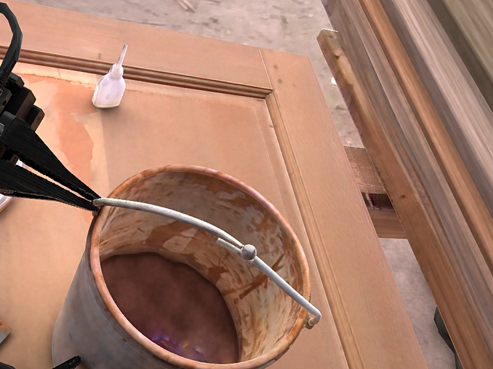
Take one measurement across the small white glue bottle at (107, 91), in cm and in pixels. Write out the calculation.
Real size ≈ 3.5 cm
Edge pixels: (95, 87), (122, 96)
Size in pixels = √((122 - 95)² + (96 - 87)²) = 28 px
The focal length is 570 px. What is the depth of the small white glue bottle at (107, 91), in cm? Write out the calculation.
Distance from the camera = focal length × real size / size in pixels = 570 × 3.5 / 28 = 71.2 cm
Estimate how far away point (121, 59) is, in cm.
68.5
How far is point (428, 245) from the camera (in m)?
0.831
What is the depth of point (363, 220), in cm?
79.9
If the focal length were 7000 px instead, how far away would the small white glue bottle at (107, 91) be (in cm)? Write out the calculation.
Distance from the camera = focal length × real size / size in pixels = 7000 × 3.5 / 28 = 875.0 cm
